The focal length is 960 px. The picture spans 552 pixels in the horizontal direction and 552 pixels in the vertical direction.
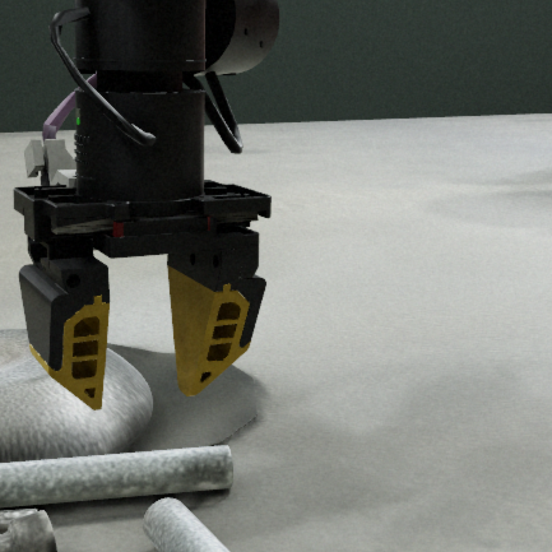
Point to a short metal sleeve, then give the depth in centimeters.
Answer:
(161,523), 46.9 centimeters

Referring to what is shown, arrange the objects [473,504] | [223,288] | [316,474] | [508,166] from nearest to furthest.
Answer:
[223,288] → [473,504] → [316,474] → [508,166]

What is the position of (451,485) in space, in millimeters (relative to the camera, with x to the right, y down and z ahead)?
(100, 119, 558)

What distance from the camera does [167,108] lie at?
39.6 cm

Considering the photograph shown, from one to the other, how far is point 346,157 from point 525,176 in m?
0.469

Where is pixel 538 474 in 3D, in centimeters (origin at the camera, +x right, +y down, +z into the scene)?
(15.2, 11.5, 57.2)

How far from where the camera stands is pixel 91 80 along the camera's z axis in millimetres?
519

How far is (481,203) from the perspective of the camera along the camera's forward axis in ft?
4.979

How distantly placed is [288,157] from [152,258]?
1064 millimetres

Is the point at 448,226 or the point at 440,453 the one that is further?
the point at 448,226

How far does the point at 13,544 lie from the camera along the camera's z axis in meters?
0.451

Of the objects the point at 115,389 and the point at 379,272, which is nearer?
the point at 115,389

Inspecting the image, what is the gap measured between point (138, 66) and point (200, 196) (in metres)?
0.064

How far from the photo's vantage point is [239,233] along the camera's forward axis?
0.437 metres

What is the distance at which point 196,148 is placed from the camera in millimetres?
413

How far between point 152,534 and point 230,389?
0.236 m

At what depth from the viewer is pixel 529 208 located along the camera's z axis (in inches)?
57.73

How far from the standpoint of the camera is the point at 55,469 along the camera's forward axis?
52.1cm
